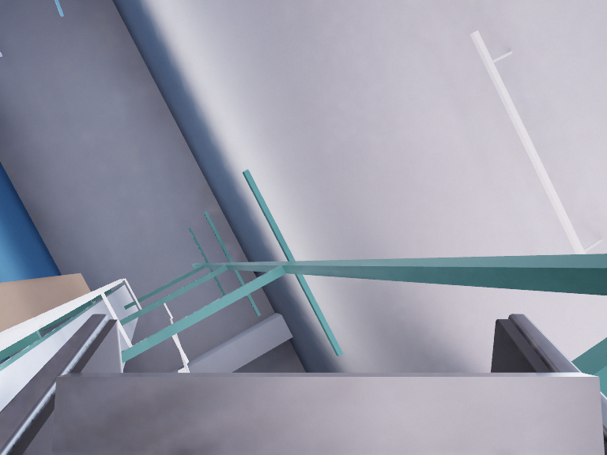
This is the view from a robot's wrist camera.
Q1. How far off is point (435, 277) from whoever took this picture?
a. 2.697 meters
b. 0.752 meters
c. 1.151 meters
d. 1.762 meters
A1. c. 1.151 meters

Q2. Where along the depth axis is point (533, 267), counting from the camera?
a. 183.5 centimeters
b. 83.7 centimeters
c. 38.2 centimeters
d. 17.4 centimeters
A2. b. 83.7 centimeters

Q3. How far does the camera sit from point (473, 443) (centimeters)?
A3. 2.9 centimeters.

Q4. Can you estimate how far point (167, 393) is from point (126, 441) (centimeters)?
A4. 0.3 centimeters.

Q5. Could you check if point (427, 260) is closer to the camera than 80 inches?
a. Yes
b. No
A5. a. Yes

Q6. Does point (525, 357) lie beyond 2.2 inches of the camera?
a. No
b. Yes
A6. b. Yes

